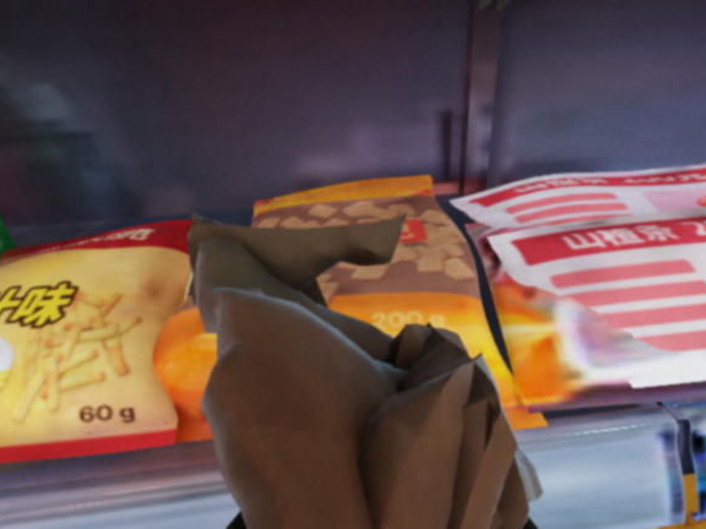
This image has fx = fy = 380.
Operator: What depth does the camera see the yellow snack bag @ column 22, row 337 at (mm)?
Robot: around 213mm
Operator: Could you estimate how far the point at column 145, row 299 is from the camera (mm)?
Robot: around 236mm
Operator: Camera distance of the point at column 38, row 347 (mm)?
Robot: around 207mm
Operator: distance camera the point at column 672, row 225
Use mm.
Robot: around 234mm
